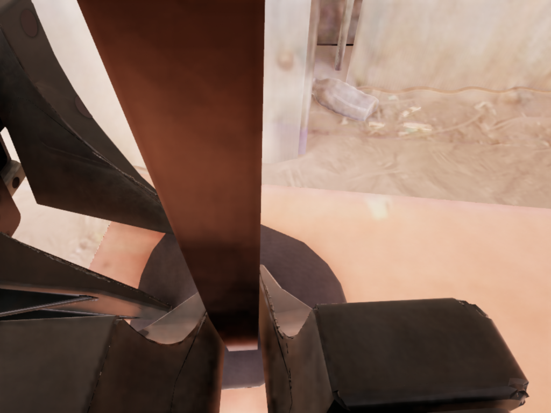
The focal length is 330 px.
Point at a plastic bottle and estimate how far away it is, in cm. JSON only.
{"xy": [351, 97], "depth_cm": 48.2}
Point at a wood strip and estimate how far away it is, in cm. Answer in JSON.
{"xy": [169, 77], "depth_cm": 2.8}
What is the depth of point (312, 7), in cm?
31.3
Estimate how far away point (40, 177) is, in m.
0.155
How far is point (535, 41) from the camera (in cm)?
48.5
